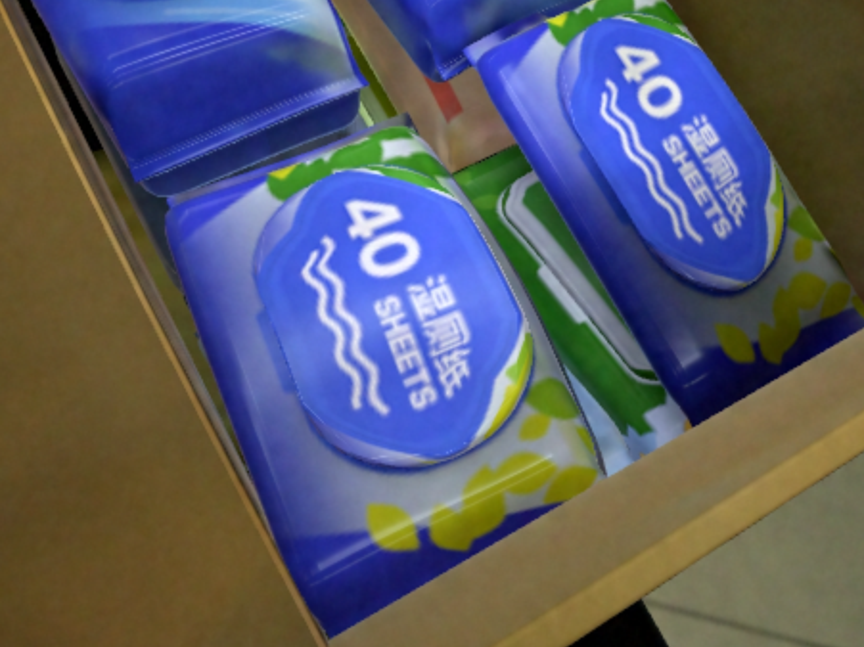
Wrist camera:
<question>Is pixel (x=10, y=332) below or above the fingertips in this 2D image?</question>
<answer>Above</answer>
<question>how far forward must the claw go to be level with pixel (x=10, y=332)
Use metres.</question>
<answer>0.088 m</answer>
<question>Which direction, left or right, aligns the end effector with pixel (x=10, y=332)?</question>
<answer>Left</answer>
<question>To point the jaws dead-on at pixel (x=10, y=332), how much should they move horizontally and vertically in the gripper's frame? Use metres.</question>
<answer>0.132 m to the left / 0.011 m down</answer>
